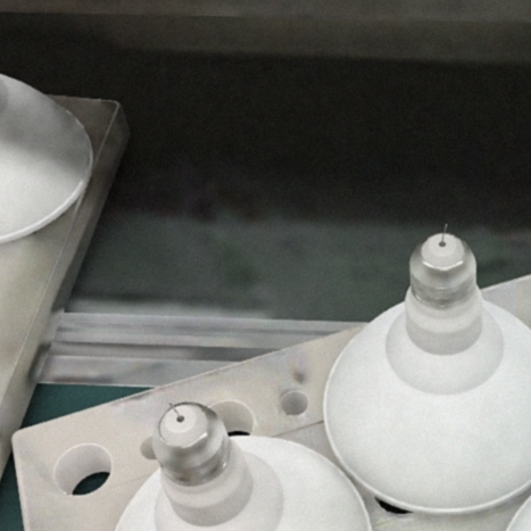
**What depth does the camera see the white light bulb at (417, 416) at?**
466 millimetres

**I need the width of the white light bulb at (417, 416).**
108 millimetres

